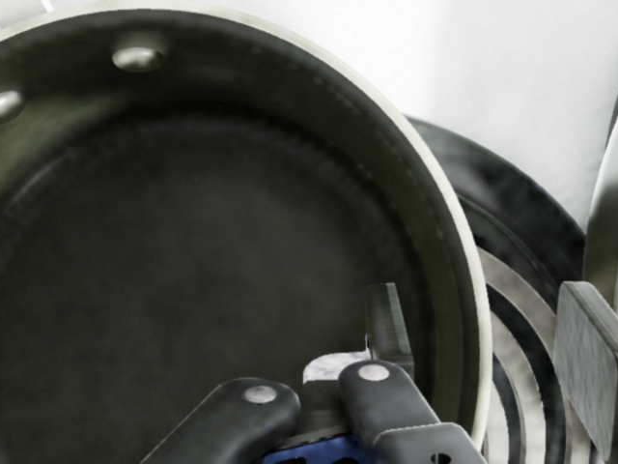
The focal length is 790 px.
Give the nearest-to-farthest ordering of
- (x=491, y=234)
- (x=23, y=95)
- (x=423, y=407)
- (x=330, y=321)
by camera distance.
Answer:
(x=423, y=407) → (x=23, y=95) → (x=330, y=321) → (x=491, y=234)

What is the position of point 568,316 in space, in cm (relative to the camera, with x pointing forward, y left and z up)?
(16.3, -5.3, -1.7)

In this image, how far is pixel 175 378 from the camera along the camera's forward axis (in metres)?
0.211

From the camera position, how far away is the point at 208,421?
0.114 metres

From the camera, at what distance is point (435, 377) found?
199 millimetres

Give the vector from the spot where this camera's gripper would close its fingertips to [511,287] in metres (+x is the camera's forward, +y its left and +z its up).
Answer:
(0.064, -0.024, 0.003)

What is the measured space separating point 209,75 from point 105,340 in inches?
3.05

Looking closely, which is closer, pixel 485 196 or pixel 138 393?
pixel 138 393

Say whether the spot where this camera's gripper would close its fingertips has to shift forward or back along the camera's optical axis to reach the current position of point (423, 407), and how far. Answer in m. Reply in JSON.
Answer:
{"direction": "back", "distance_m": 0.058}

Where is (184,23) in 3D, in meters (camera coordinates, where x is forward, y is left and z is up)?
(0.163, 0.026, 0.043)

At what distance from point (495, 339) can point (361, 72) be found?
3.55 inches

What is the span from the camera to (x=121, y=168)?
0.722ft

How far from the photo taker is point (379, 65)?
0.226 m

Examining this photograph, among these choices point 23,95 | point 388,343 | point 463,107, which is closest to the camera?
point 388,343

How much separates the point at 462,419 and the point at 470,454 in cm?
5.3

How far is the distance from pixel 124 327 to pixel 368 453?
0.120m

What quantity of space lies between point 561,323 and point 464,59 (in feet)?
0.303

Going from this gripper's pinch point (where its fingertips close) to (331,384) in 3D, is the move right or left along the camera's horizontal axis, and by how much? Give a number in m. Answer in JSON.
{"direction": "left", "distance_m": 0.032}

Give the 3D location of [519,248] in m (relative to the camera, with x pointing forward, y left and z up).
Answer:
(0.255, -0.067, -0.005)

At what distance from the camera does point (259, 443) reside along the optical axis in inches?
4.43

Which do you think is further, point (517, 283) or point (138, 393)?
point (517, 283)

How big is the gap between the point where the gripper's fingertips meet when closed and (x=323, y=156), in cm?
6.6

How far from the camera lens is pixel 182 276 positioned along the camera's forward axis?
215mm

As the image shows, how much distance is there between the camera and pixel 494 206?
0.239m

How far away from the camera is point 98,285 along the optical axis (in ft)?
0.708

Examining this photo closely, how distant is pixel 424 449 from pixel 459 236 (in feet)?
0.199

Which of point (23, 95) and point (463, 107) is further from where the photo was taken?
point (463, 107)
